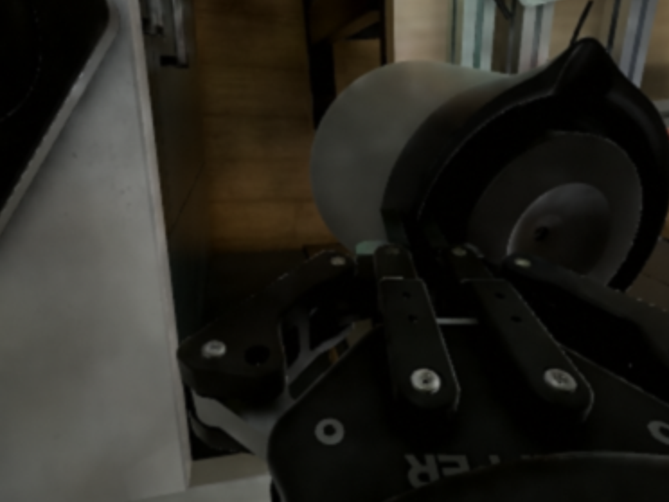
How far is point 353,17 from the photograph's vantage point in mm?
644

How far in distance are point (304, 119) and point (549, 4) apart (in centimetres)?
87.7

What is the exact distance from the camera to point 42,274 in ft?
1.13

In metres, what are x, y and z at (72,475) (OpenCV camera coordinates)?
(-0.288, 0.248, 0.433)

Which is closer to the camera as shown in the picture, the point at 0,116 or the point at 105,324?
the point at 0,116

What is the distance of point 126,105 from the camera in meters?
0.31

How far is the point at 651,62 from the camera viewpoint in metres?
0.53

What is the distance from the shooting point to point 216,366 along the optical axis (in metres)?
0.08

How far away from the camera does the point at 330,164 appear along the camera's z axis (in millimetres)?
243

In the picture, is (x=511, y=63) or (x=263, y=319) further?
(x=511, y=63)

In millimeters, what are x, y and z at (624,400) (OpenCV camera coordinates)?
(58, 30, 77)

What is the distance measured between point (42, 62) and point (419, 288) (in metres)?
0.30

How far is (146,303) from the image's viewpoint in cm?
37.8

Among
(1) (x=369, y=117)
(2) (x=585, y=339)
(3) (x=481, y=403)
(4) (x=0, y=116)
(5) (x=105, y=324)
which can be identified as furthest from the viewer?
(5) (x=105, y=324)

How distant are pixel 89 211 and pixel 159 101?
21.5 cm

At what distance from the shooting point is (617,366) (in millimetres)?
108

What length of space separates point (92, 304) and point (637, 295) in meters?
1.27

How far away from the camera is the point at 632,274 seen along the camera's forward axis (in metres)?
0.19

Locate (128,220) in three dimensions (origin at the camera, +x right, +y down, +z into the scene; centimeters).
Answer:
(-18.4, -2.8, 34.5)

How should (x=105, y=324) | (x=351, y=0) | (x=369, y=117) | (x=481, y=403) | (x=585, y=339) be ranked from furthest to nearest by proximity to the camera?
(x=351, y=0)
(x=105, y=324)
(x=369, y=117)
(x=585, y=339)
(x=481, y=403)

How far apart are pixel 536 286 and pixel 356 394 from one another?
6.7cm

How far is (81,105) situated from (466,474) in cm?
36.6
